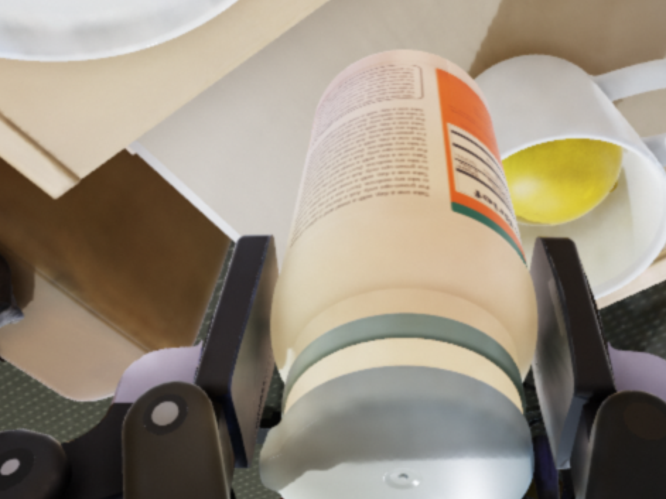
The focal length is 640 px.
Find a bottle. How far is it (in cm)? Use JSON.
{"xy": [430, 386], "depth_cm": 8.6}
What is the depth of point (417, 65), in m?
0.160
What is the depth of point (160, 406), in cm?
8.9
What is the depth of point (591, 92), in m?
0.279
